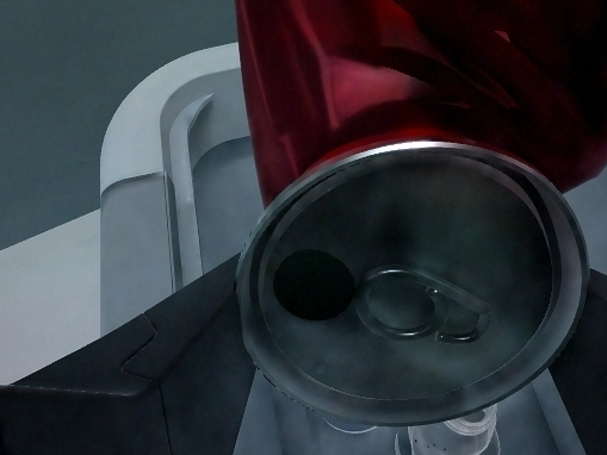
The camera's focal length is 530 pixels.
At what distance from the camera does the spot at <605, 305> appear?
7.7 centimetres
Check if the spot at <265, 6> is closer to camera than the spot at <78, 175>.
yes
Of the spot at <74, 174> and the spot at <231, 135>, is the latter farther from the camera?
no
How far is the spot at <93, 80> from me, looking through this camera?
176.8 centimetres
